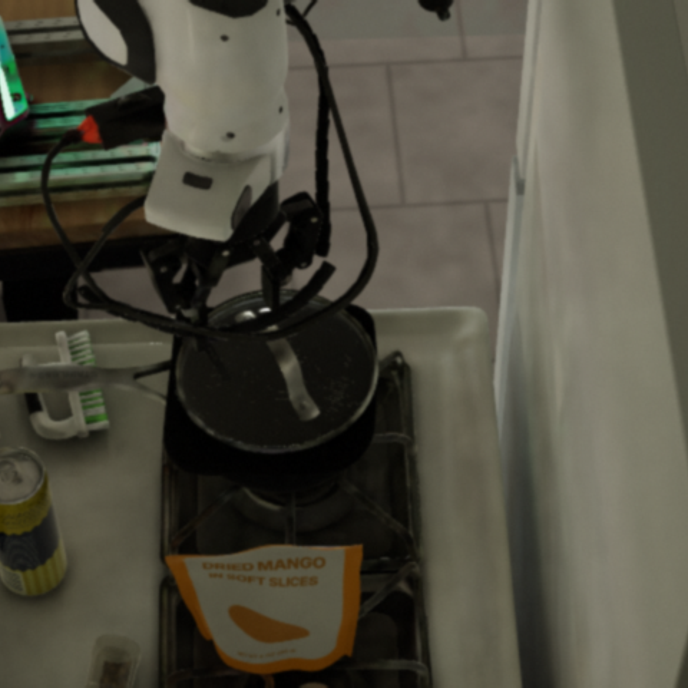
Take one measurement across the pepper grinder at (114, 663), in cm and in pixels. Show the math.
True span ~ 3.8 cm
Edges: (90, 659), (137, 667)
Span in the image = sqrt((137 - 90)**2 + (667 - 659)**2) = 48 px
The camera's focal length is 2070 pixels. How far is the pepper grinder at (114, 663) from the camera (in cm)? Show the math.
Depth = focal length * true span / span in the image = 2070 * 3.8 / 48 = 163.9 cm
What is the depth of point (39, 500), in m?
1.63
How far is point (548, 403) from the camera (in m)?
1.70
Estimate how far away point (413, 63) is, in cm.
338.1
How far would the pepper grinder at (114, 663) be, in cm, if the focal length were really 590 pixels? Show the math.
Depth = focal length * true span / span in the image = 590 * 3.8 / 48 = 46.7 cm
